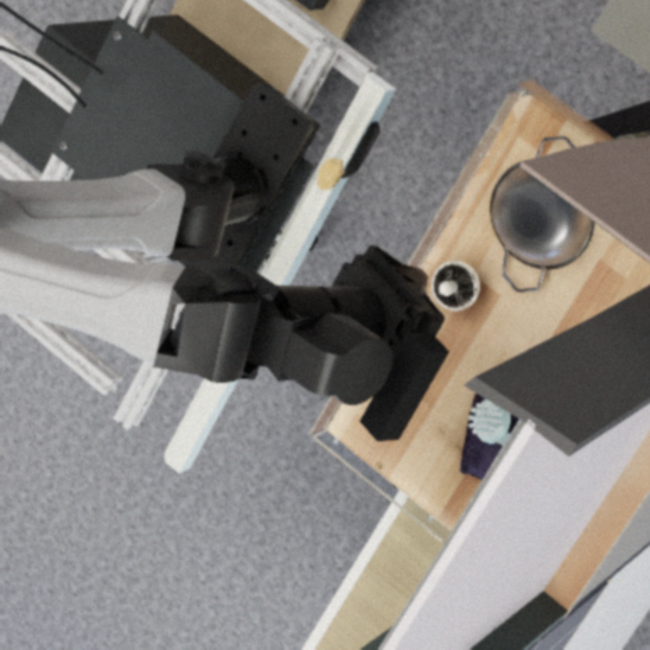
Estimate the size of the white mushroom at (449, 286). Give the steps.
Actual span ~ 4.7 cm
Edges: (431, 286), (480, 286)
Apparent span = 480 - 431 = 49 px
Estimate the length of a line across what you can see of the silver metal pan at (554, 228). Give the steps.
Actual span ~ 9.1 cm
Edges: (490, 202), (566, 265)
Apparent span = sqrt((566 - 490)**2 + (265 - 202)**2) = 99 px
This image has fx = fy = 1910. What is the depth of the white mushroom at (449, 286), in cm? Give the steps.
Depth = focal length * actual span / apparent span = 1910 * 4.7 / 49 = 183.2 cm
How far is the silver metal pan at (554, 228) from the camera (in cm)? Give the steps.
Depth = focal length * actual span / apparent span = 1910 * 9.1 / 99 = 175.6 cm
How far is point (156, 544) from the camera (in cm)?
269.0
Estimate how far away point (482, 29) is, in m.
2.36
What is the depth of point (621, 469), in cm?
169.8
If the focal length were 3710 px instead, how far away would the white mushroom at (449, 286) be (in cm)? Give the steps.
Depth = focal length * actual span / apparent span = 3710 * 4.7 / 49 = 355.9 cm
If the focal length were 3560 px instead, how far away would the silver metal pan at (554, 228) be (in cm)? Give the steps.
Depth = focal length * actual span / apparent span = 3560 * 9.1 / 99 = 327.2 cm
